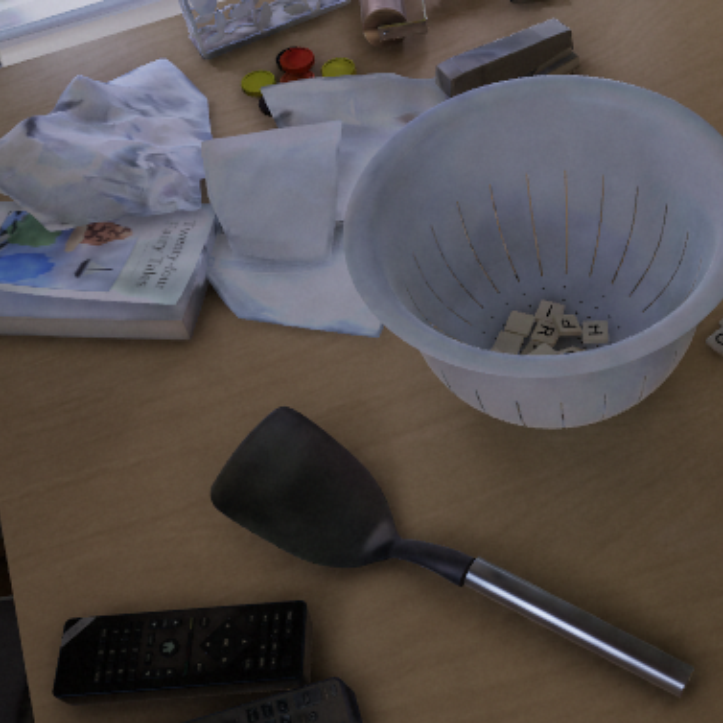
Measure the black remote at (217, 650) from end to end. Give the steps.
Actual size ≈ 16.4 cm
Edge pixels: (57, 663), (312, 643)
Apparent size = √((312 - 57)² + (663 - 643)²) = 256 px
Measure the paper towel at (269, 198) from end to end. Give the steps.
Actual size ≈ 10.3 cm
Edge pixels: (212, 207), (337, 189)
Apparent size = √((337 - 212)² + (207 - 189)²) = 126 px
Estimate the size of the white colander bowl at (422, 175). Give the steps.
Actual size ≈ 25.1 cm
Edge pixels: (428, 109), (682, 356)
Apparent size = √((682 - 428)² + (356 - 109)²) = 354 px
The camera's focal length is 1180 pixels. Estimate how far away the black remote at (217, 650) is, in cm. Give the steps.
Depth = focal length × actual size / apparent size = 1180 × 16.4 / 256 = 75.6 cm
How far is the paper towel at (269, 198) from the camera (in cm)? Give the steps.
Depth = focal length × actual size / apparent size = 1180 × 10.3 / 126 = 96.5 cm
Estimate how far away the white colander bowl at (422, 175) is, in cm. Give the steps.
Depth = focal length × actual size / apparent size = 1180 × 25.1 / 354 = 83.7 cm
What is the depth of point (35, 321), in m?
0.930
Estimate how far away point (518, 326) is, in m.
0.895
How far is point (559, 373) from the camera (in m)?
0.692
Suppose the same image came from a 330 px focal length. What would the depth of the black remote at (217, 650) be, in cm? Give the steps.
Depth = focal length × actual size / apparent size = 330 × 16.4 / 256 = 21.1 cm
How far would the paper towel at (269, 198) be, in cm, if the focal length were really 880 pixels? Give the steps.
Depth = focal length × actual size / apparent size = 880 × 10.3 / 126 = 71.9 cm
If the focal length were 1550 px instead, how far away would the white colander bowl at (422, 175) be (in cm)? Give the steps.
Depth = focal length × actual size / apparent size = 1550 × 25.1 / 354 = 109.9 cm
